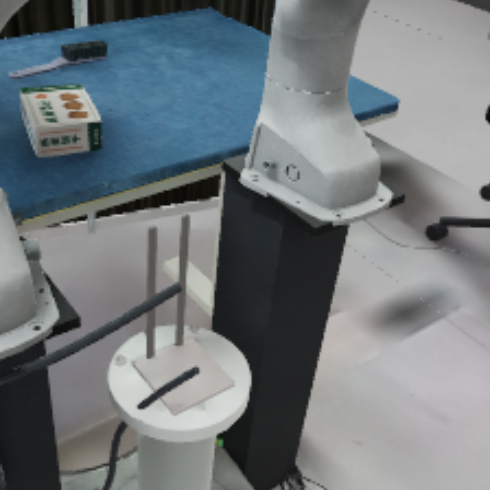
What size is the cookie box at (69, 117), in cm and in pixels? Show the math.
Actual span ≈ 11.2 cm
Opposite edges: (24, 124), (98, 113)
Apparent span = √((98 - 24)² + (124 - 113)²) = 75 px
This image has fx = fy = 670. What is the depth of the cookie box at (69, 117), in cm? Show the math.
Depth = focal length × actual span / apparent span = 670 × 11.2 / 75 = 100.1 cm
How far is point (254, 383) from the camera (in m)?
1.139
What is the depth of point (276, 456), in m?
1.319
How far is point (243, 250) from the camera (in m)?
1.040
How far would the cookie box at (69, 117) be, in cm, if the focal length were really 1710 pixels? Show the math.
Depth = focal length × actual span / apparent span = 1710 × 11.2 / 75 = 255.4 cm
